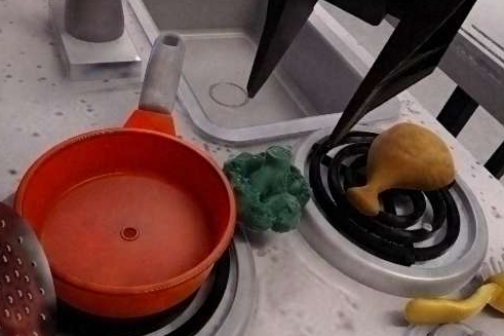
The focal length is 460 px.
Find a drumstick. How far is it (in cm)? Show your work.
Position in the image: (419, 147)
Opposite edges: (381, 132), (404, 189)
Size in the image = sqrt((404 - 381)^2 + (189 - 132)^2) = 61 px
Physical size: about 3.7 cm
Depth = focal length * physical size / size in the image = 460 * 3.7 / 61 = 27.9 cm
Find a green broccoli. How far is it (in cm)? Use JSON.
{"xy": [283, 199], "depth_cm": 23.2}
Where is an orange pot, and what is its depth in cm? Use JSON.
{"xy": [106, 251], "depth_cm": 20.3}
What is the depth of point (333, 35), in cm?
44.5
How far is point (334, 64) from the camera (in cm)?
43.0
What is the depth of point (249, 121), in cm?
43.5
